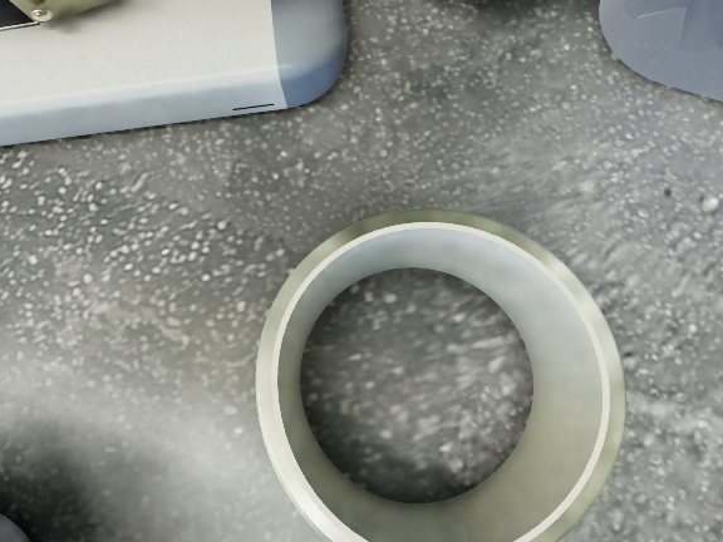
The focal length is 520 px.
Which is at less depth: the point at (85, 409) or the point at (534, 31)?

point at (85, 409)

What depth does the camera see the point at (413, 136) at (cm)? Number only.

18.3

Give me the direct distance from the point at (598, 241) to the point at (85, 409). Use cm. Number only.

17.6

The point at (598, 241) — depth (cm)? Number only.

17.4

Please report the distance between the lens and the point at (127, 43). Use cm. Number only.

16.8

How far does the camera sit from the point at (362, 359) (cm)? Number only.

16.7

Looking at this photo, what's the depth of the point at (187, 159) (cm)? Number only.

18.4

